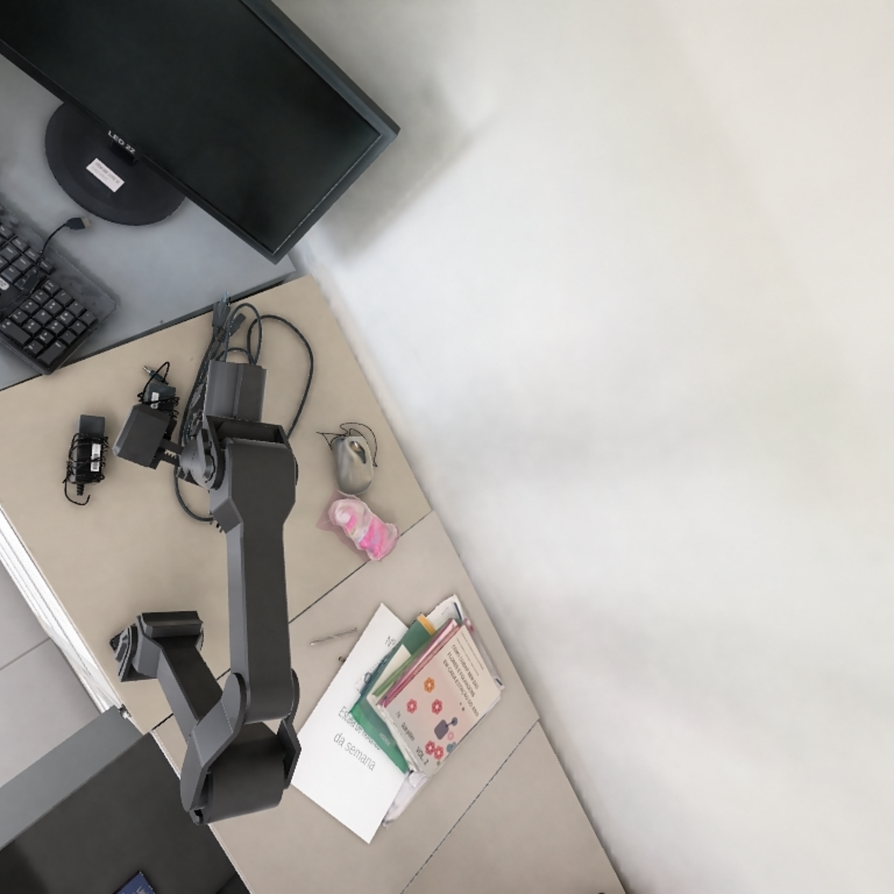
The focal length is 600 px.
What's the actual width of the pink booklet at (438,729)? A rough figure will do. 20 centimetres.
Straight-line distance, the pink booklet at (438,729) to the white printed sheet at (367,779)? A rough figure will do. 14 centimetres.
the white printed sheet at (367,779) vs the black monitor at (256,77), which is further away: The white printed sheet.
